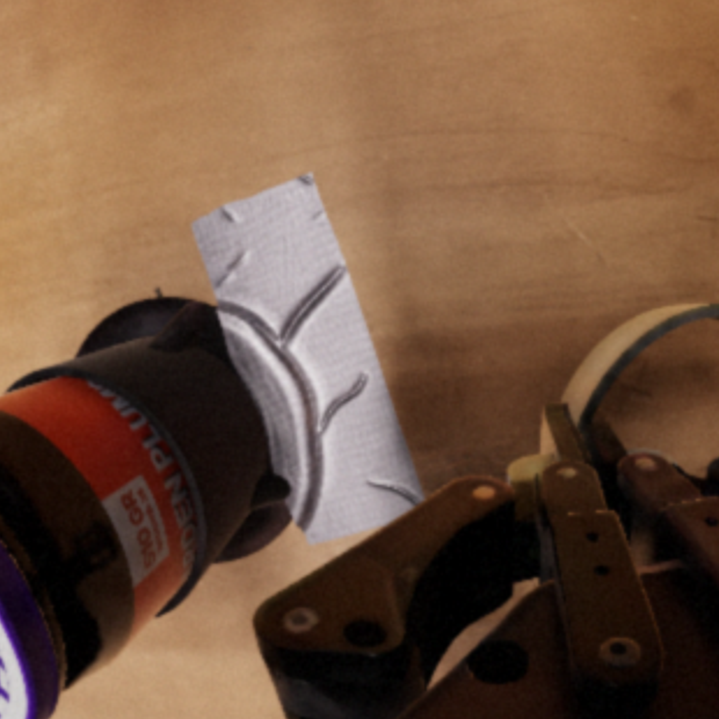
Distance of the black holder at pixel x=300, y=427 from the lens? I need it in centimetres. 21 centimeters
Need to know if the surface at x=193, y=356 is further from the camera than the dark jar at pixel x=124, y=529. Yep
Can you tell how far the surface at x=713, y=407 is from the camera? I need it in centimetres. 19 centimeters
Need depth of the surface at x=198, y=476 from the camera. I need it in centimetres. 15 centimeters
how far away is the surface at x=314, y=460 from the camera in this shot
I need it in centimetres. 21 centimeters
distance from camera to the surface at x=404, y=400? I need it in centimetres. 21 centimeters
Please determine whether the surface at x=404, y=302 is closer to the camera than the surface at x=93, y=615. Nope
